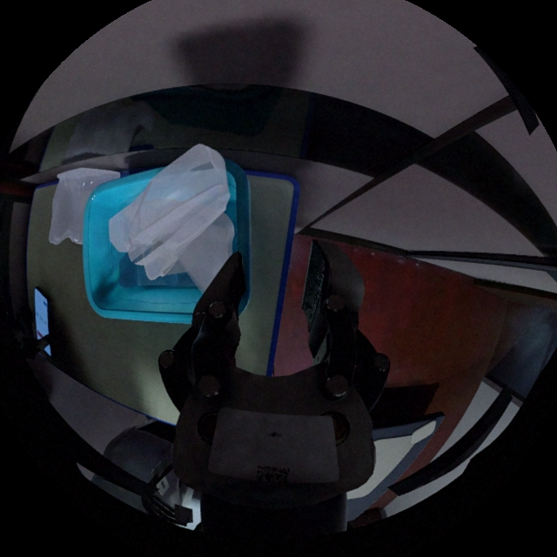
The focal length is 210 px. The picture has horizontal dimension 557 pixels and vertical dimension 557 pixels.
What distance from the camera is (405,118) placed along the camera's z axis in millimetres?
95

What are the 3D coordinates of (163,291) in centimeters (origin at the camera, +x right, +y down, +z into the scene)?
(-15.3, 1.7, 25.2)

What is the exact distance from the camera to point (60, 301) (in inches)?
10.52

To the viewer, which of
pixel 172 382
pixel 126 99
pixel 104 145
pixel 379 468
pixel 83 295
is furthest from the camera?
pixel 379 468

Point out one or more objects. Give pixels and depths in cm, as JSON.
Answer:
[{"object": "smartphone", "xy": [41, 304], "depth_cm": 25.6}]

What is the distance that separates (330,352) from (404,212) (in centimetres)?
47.9

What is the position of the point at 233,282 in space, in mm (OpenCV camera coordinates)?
(-23, 2, 106)

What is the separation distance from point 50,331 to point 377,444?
1529mm

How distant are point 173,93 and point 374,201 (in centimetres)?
42.0

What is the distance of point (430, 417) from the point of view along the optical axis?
910 millimetres

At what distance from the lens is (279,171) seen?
0.25m

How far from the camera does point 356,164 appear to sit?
188 mm

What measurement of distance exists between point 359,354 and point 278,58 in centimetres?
15.9

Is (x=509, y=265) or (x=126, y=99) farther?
(x=509, y=265)

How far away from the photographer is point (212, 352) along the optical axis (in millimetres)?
68

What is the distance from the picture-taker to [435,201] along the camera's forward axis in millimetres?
293

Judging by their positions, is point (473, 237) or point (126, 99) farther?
point (473, 237)

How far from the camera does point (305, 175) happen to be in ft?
0.82
